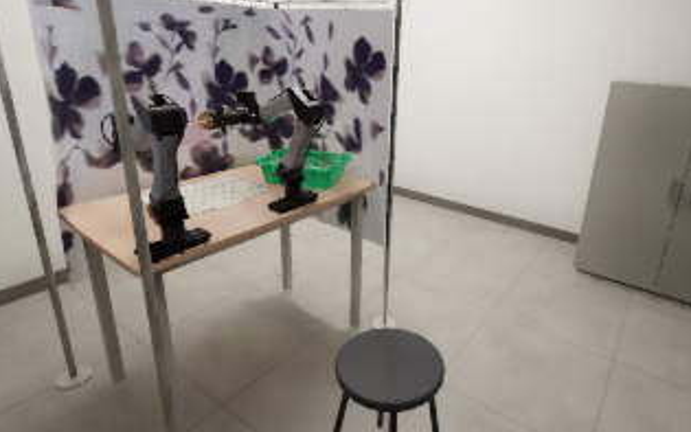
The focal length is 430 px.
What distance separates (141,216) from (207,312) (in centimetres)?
135.3

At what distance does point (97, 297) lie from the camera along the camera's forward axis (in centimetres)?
172.8

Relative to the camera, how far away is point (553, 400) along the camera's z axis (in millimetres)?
1690

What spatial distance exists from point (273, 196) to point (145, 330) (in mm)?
994

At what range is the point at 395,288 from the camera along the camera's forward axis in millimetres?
2472

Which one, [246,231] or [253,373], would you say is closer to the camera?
[246,231]

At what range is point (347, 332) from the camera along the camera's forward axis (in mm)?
2129

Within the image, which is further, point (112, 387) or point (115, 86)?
point (112, 387)

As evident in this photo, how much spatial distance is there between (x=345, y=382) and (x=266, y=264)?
162.4 centimetres

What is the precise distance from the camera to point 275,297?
7.944 ft

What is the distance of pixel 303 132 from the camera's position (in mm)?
1469

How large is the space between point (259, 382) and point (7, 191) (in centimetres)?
155.8

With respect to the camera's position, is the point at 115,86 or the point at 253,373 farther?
the point at 253,373

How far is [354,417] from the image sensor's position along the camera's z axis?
167.1cm

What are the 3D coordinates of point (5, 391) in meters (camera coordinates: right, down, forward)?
(-1.263, 0.657, 1.879)

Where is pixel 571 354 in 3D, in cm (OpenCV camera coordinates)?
(108.1, 64.1, 192.5)

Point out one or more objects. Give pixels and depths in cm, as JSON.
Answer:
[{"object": "white drying mat", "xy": [200, 191], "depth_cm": 177.7}]

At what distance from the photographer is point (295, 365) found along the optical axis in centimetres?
193.9
